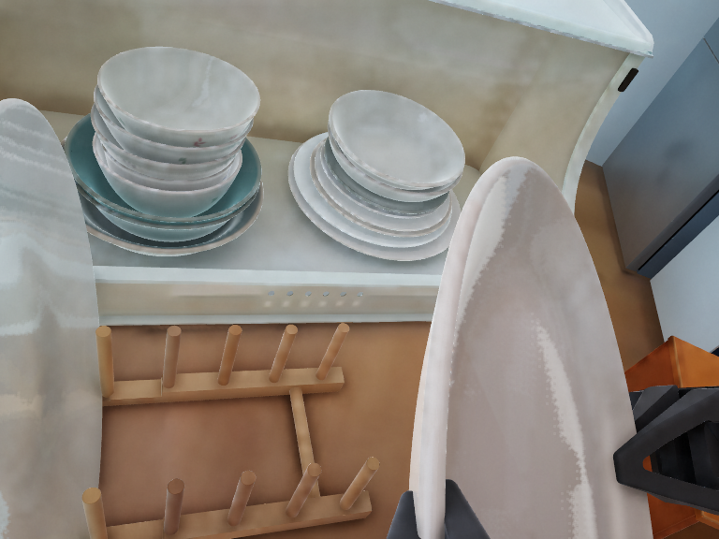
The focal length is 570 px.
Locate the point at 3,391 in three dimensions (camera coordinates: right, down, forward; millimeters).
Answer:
(-170, 59, 287)

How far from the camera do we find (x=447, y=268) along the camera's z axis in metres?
0.119

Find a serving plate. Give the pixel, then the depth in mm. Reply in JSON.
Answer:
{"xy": [548, 440], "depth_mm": 222}

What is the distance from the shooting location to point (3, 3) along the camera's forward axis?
519 millimetres

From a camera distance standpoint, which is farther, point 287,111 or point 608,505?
point 287,111

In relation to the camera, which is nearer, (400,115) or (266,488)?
(266,488)

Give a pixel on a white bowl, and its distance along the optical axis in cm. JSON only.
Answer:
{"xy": [143, 164], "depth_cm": 42.8}

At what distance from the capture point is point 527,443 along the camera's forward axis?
20.0 centimetres

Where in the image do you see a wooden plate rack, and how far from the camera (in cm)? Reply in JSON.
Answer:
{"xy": [212, 387], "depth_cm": 44.0}

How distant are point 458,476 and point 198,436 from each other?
1.069 ft

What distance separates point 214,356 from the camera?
47.7cm

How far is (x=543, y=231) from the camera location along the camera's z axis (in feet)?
0.753

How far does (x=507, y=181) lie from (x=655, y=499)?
3.653ft

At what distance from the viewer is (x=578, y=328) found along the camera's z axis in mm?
273

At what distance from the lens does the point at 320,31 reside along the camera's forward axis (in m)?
0.595

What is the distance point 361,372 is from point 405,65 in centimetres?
35.5

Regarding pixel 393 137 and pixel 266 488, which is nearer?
pixel 266 488

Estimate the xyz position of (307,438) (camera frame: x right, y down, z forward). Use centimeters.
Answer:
(-3.9, 12.9, 44.0)

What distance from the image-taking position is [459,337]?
0.160 metres

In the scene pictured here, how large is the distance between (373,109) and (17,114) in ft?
1.366
